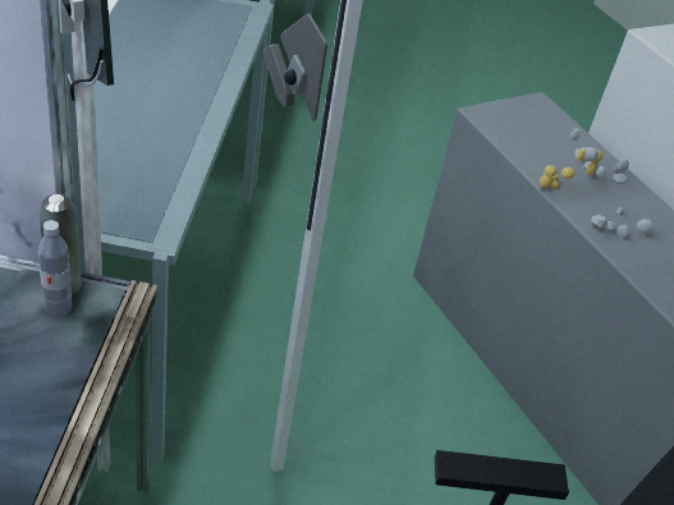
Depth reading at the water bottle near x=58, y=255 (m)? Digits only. 2.00
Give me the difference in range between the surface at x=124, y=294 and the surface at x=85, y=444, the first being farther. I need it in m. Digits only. 0.34
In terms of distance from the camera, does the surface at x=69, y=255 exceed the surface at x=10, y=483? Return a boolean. True
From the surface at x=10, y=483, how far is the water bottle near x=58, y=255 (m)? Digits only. 0.47
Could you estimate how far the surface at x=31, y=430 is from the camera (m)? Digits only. 1.87
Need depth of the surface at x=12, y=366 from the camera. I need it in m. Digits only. 1.99
